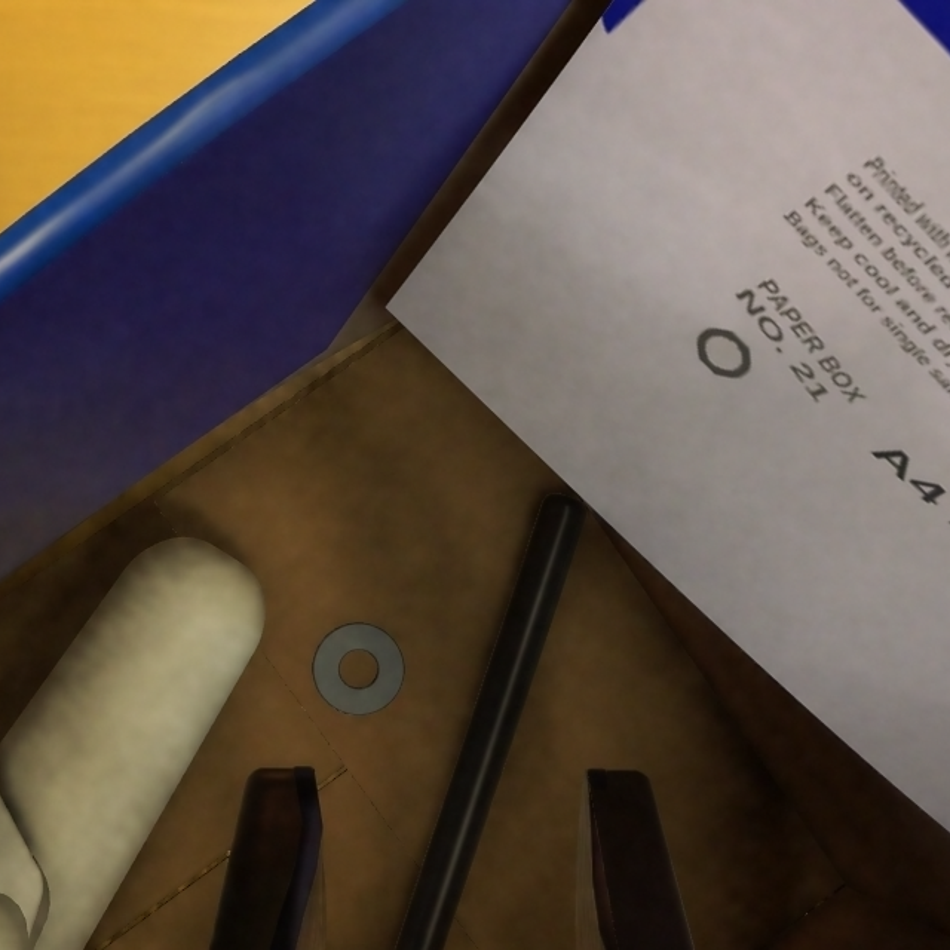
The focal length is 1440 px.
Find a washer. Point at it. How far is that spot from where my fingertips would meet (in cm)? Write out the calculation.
Where the fingertips would meet: pixel (453, 841), depth ≈ 14.9 cm
Washer: pixel (385, 683), depth ≈ 30.6 cm
Ahead = object depth - fingertip depth = 30.6 - 14.9 = 15.7 cm
Right of the fingertips ≈ -1.2 cm
Down from the fingertips ≈ 0.6 cm
Straight-line distance = sqrt(ahead^2 + right^2 + down^2) = sqrt(15.7^2 + (-1.2)^2 + 0.6^2) = 15.8 cm
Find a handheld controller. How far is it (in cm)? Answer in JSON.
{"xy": [33, 886], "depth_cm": 25.7}
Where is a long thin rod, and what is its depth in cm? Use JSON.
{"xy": [523, 650], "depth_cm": 30.1}
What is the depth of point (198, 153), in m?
0.082
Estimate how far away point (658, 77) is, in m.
0.104
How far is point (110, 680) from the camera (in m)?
0.272
